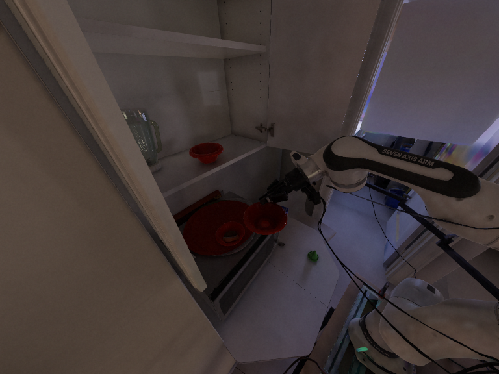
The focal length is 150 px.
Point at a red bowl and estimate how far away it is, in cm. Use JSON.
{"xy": [258, 220], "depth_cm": 56.1}
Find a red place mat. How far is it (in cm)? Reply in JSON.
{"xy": [192, 243], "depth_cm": 78.1}
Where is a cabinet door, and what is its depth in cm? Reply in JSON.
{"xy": [97, 102], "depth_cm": 10.0}
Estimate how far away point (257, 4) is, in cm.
57.9
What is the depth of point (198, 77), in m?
0.736
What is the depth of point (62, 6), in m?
0.078
